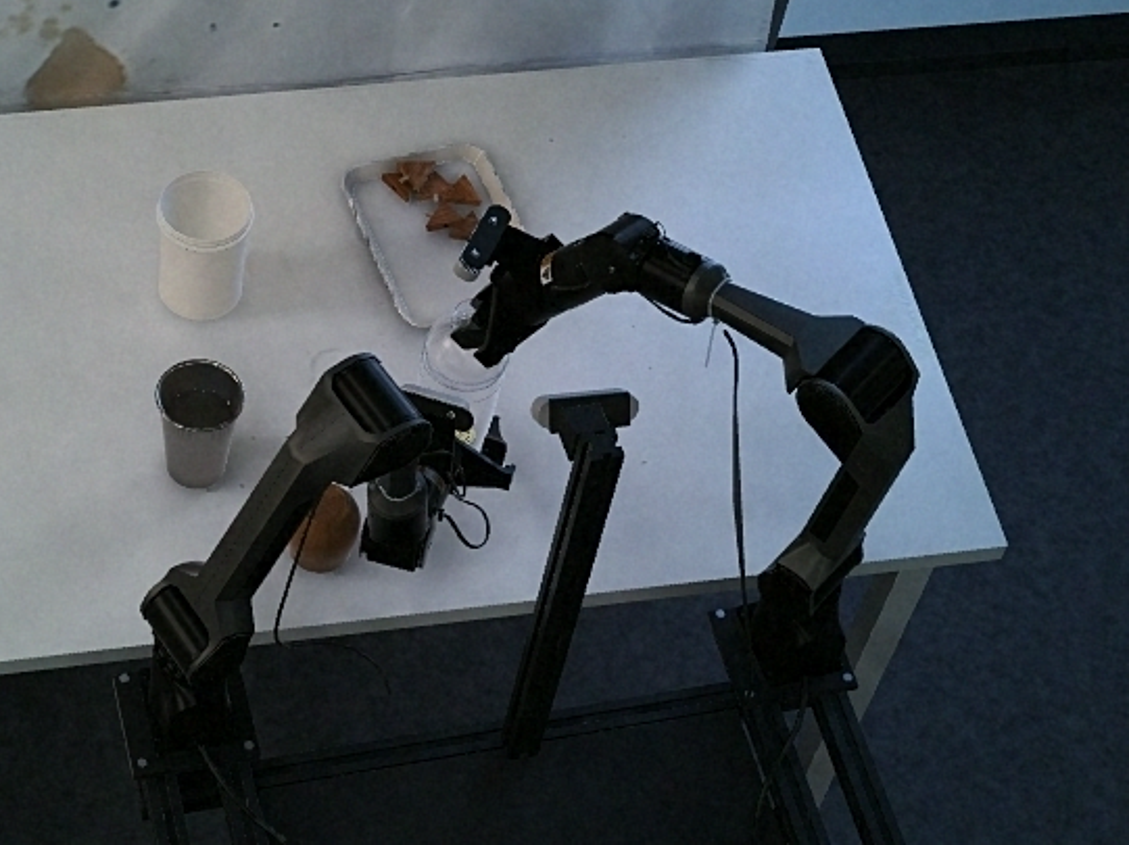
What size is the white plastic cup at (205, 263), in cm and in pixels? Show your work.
Actual span ≈ 16.7 cm
Edge pixels: (205, 169), (205, 321)
Span in pixels = 321 − 169 = 152 px
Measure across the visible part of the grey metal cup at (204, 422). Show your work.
Actual span ≈ 7.9 cm
Edge pixels: (163, 429), (237, 417)
Span in pixels = √((237 − 163)² + (429 − 417)²) = 75 px
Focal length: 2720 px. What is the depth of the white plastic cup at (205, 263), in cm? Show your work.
Depth = focal length × actual span ÷ span in pixels = 2720 × 16.7 ÷ 152 = 298.8 cm
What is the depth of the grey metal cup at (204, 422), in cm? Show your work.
Depth = focal length × actual span ÷ span in pixels = 2720 × 7.9 ÷ 75 = 286.5 cm
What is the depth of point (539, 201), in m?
3.069
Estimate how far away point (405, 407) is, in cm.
238.0
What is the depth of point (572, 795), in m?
2.648
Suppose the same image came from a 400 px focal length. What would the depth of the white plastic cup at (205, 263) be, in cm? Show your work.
Depth = focal length × actual span ÷ span in pixels = 400 × 16.7 ÷ 152 = 43.9 cm
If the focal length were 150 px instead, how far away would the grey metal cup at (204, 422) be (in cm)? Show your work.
Depth = focal length × actual span ÷ span in pixels = 150 × 7.9 ÷ 75 = 15.8 cm
